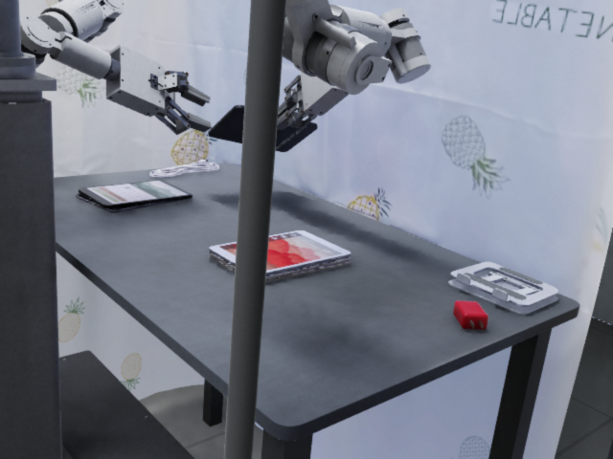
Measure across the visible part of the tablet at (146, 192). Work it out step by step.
Real size: about 19.3 cm
Opposite edges: (88, 198), (180, 189)
Size in pixels = sqrt((180 - 88)^2 + (198 - 189)^2) = 92 px
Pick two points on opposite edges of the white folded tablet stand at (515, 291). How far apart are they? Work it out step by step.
Real size: about 14.7 cm
Opposite edges: (458, 269), (548, 304)
Size in pixels = sqrt((548 - 458)^2 + (304 - 269)^2) = 97 px
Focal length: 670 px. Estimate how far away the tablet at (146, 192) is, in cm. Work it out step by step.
Distance from the camera = focal length * real size / size in pixels = 670 * 19.3 / 92 = 140.6 cm
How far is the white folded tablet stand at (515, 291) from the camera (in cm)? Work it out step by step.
Distance from the camera = focal length * real size / size in pixels = 670 * 14.7 / 97 = 101.5 cm
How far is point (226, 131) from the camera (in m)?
1.354
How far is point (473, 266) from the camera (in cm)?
110.8
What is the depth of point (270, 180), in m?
0.441
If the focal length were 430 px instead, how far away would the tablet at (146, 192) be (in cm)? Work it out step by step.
Distance from the camera = focal length * real size / size in pixels = 430 * 19.3 / 92 = 90.2 cm
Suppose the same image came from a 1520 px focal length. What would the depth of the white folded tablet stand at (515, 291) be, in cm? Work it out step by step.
Distance from the camera = focal length * real size / size in pixels = 1520 * 14.7 / 97 = 230.4 cm
